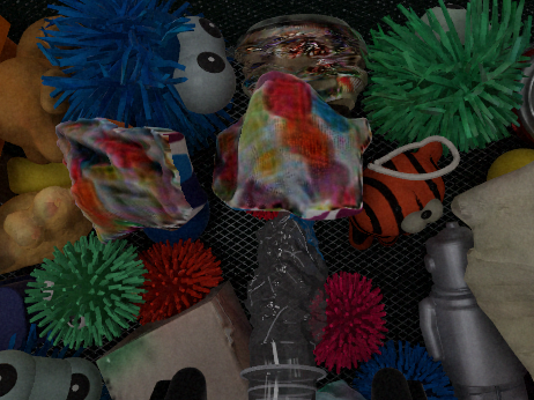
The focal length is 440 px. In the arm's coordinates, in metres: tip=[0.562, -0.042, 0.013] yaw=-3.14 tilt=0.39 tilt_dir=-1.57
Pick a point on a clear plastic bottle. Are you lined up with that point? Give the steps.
Clear plastic bottle: pixel (288, 305)
Going straight down, the gripper lands at: (291, 341)
Offset right in the picture ≈ -0.001 m
Offset up in the picture ≈ 0.014 m
Picture right, in the arm's axes = (cos(yaw), sin(yaw)) = (cos(-3.14), sin(-3.14)) = (-1.000, -0.002)
Picture up, in the arm's axes = (-sin(yaw), cos(yaw)) = (0.002, -1.000)
Move = offset right * picture right + offset up * picture up = -0.001 * (-1.000, -0.002) + 0.014 * (0.002, -1.000) = (0.001, -0.014) m
Target = tip + move = (0.562, -0.042) + (0.001, -0.014) = (0.563, -0.056) m
Length of the move = sqrt(0.001^2 + (-0.014)^2) = 0.014 m
Lined up (within 0.02 m)? 0.014 < 0.02, so yes
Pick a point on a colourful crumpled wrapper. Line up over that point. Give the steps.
Colourful crumpled wrapper: pixel (140, 191)
Going straight down, the gripper lands at: (291, 341)
Offset right in the picture ≈ -0.054 m
Offset up in the picture ≈ 0.055 m
Picture right, in the arm's axes = (cos(yaw), sin(yaw)) = (cos(-3.14), sin(-3.14)) = (-1.000, -0.002)
Picture up, in the arm's axes = (-sin(yaw), cos(yaw)) = (0.002, -1.000)
Move = offset right * picture right + offset up * picture up = -0.054 * (-1.000, -0.002) + 0.055 * (0.002, -1.000) = (0.054, -0.055) m
Target = tip + move = (0.562, -0.042) + (0.054, -0.055) = (0.616, -0.097) m
Length of the move = sqrt(0.054^2 + (-0.055)^2) = 0.077 m
Lined up before moving (within 0.02 m)? 0.077 >= 0.02, so no
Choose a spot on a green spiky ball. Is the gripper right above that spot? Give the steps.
Green spiky ball: pixel (434, 94)
Going straight down, the gripper lands at: (291, 341)
Offset right in the picture ≈ 0.057 m
Offset up in the picture ≈ 0.094 m
Picture right, in the arm's axes = (cos(yaw), sin(yaw)) = (cos(-3.14), sin(-3.14)) = (-1.000, -0.002)
Picture up, in the arm's axes = (-sin(yaw), cos(yaw)) = (0.002, -1.000)
Move = offset right * picture right + offset up * picture up = 0.057 * (-1.000, -0.002) + 0.094 * (0.002, -1.000) = (-0.057, -0.094) m
Target = tip + move = (0.562, -0.042) + (-0.057, -0.094) = (0.505, -0.136) m
Length of the move = sqrt((-0.057)^2 + (-0.094)^2) = 0.110 m
Lined up (within 0.02 m)? 0.110 >= 0.02, so no
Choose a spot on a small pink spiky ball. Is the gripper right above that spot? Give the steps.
Small pink spiky ball: pixel (347, 303)
Going straight down, the gripper lands at: (291, 341)
Offset right in the picture ≈ 0.023 m
Offset up in the picture ≈ 0.010 m
Picture right, in the arm's axes = (cos(yaw), sin(yaw)) = (cos(-3.14), sin(-3.14)) = (-1.000, -0.002)
Picture up, in the arm's axes = (-sin(yaw), cos(yaw)) = (0.002, -1.000)
Move = offset right * picture right + offset up * picture up = 0.023 * (-1.000, -0.002) + 0.010 * (0.002, -1.000) = (-0.023, -0.010) m
Target = tip + move = (0.562, -0.042) + (-0.023, -0.010) = (0.539, -0.052) m
Length of the move = sqrt((-0.023)^2 + (-0.010)^2) = 0.025 m
Lined up (within 0.02 m)? 0.025 >= 0.02, so no
